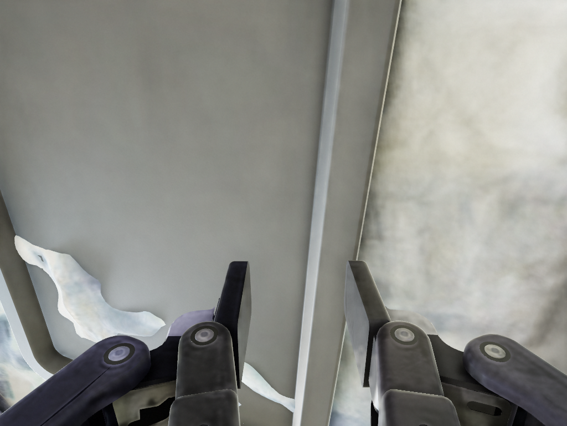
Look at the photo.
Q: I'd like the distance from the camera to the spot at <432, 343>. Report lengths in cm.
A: 9.4 centimetres.
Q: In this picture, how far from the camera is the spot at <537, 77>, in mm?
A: 123 millimetres.
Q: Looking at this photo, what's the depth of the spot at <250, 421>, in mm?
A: 262 millimetres.
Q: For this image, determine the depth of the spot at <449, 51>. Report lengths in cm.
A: 13.0 centimetres.
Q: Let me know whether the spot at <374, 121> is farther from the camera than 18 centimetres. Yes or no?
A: No.
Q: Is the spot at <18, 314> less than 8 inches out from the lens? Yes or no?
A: No.
